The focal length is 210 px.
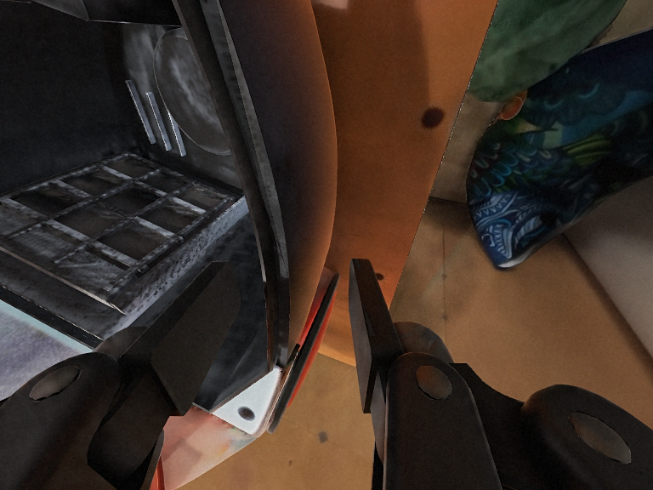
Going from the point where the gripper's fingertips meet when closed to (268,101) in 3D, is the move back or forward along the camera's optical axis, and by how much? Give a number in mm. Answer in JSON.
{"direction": "back", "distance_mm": 34}

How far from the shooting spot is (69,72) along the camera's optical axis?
134 millimetres

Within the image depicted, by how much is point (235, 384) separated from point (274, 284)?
68mm

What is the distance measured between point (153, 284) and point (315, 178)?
11.4cm

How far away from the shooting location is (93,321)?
10.3 cm

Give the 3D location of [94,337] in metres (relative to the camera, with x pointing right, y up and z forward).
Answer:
(-0.120, -0.048, 0.108)

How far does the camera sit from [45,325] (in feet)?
0.36

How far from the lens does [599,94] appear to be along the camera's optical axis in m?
0.44

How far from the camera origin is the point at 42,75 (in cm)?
12.7

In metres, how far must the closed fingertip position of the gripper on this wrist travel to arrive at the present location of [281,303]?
0.01

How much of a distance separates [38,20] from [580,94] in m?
0.81

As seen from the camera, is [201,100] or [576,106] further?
[576,106]

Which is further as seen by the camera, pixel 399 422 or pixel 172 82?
pixel 172 82

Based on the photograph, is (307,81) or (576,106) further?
(576,106)

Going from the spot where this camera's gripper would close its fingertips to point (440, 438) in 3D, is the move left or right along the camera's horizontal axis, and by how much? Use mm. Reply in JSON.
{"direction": "right", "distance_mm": 27}

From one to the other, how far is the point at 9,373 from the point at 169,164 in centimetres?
16.5

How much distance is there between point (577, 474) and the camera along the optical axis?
0.95 inches

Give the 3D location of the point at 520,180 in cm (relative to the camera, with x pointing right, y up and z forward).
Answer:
(54.9, 18.2, 59.3)

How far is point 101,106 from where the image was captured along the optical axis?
6.19 inches

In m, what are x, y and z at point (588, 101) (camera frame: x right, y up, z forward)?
(0.567, 0.310, 0.453)

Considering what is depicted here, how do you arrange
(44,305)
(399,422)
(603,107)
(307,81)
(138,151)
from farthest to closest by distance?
(603,107), (138,151), (44,305), (307,81), (399,422)

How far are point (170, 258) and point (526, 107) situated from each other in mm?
809

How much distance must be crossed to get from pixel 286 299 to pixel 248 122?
48 mm

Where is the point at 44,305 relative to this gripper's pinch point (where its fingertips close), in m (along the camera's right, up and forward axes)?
(-0.127, -0.018, 0.024)

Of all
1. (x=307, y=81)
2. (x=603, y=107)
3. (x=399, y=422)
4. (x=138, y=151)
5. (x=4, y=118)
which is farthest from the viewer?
(x=603, y=107)

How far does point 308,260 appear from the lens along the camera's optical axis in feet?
0.24

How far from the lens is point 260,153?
0.04m
